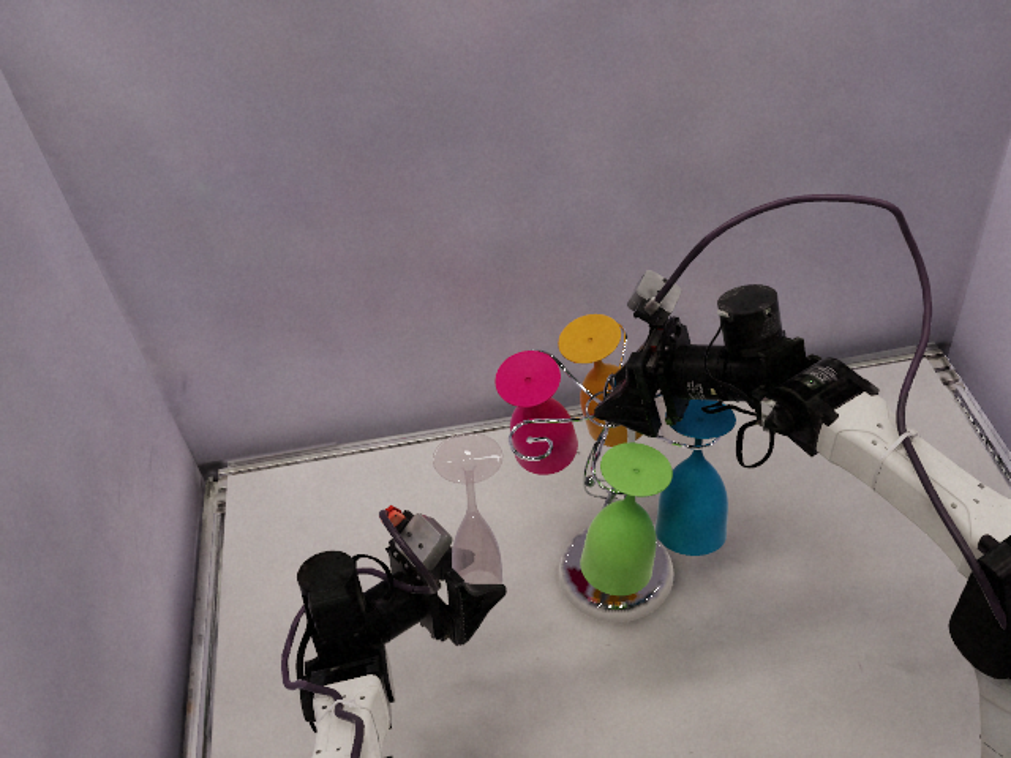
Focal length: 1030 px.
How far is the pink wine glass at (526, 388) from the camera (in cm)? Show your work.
Real size ≈ 7.2 cm
Endpoints: (499, 394), (560, 381)
Size in pixels = √((560 - 499)² + (394 - 381)²) = 62 px
Distance = focal length · real size / size in pixels = 1030 · 7.2 / 62 = 119.6 cm
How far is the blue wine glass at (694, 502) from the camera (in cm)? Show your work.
Real size ≈ 7.7 cm
Endpoints: (659, 502), (728, 502)
Size in pixels = 728 - 659 = 69 px
Distance = focal length · real size / size in pixels = 1030 · 7.7 / 69 = 114.9 cm
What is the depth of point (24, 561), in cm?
97.6
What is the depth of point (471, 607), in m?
1.105
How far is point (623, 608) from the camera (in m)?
1.331
